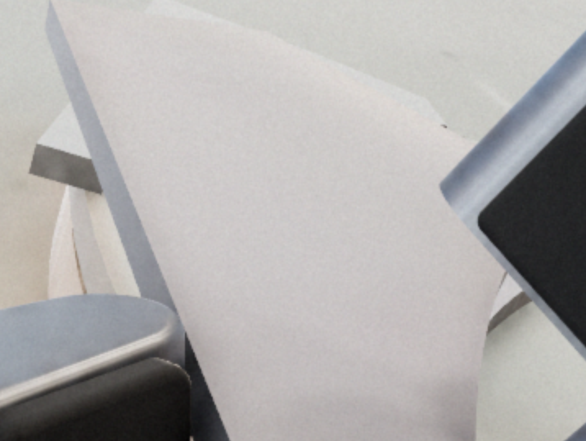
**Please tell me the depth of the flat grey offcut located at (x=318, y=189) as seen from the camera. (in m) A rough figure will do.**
Roughly 0.15 m.

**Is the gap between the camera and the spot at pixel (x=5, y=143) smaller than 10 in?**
No.

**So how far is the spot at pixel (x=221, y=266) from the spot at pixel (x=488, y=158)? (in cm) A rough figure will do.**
Roughly 4 cm.

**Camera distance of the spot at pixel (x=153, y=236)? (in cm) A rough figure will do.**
Roughly 12 cm.

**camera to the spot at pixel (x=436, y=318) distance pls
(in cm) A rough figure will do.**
Roughly 12 cm.

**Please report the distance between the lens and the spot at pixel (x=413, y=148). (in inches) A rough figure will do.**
Roughly 7 in.

